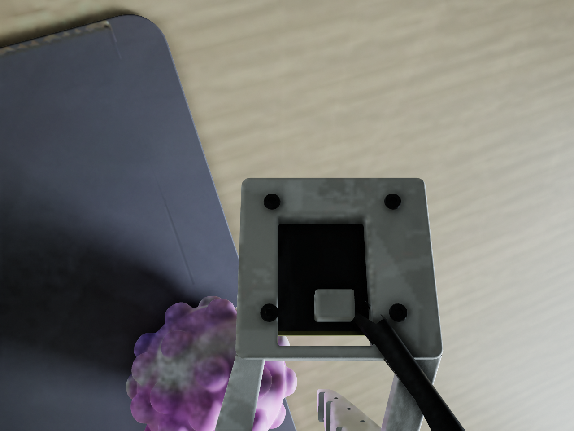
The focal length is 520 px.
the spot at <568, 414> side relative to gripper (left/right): Right
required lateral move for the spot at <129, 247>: Left
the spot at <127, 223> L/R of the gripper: Left
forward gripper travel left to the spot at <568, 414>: 5 inches
